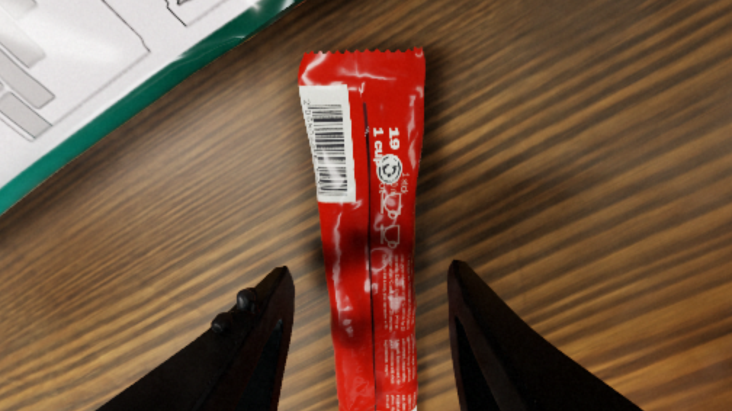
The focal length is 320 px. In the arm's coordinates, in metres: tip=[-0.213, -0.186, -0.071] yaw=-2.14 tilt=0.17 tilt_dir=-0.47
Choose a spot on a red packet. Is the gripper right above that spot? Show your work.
Red packet: pixel (378, 92)
Going straight down, the gripper lands at: (368, 261)
Error right in the image ~ 0.003 m
Error up in the image ~ 0.057 m
Image right, in the arm's axes = (cos(yaw), sin(yaw)) = (cos(-2.14), sin(-2.14)) = (-0.539, -0.842)
Image up, in the arm's axes = (-sin(yaw), cos(yaw)) = (0.842, -0.539)
Move = error right * image right + error up * image up = 0.003 * (-0.539, -0.842) + 0.057 * (0.842, -0.539) = (0.046, -0.033) m
Goal = tip + move = (-0.213, -0.186) + (0.046, -0.033) = (-0.167, -0.219) m
Distance to move = sqrt(0.046**2 + (-0.033)**2) = 0.057 m
Lined up (within 0.02 m)? 0.057 >= 0.02, so no
